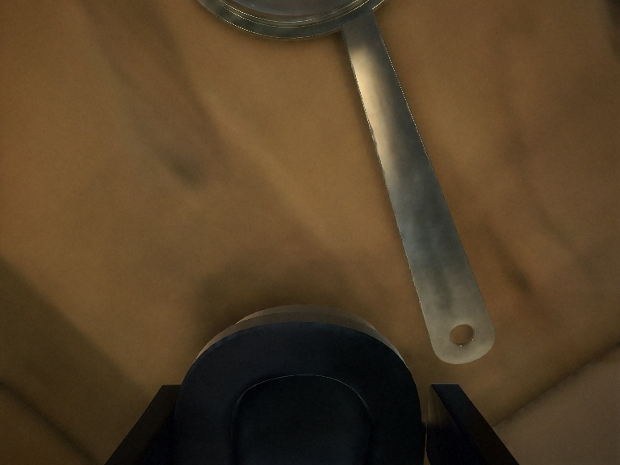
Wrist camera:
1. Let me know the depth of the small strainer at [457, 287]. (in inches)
Approx. 4.0 in.
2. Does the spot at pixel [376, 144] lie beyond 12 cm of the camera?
No.
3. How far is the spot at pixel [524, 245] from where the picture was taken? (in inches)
Approx. 4.0 in.
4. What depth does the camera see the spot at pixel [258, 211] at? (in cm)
Approx. 9.8 cm.
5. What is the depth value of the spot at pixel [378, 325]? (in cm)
Approx. 10.5 cm.
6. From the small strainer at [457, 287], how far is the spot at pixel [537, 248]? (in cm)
Approx. 2.7 cm.
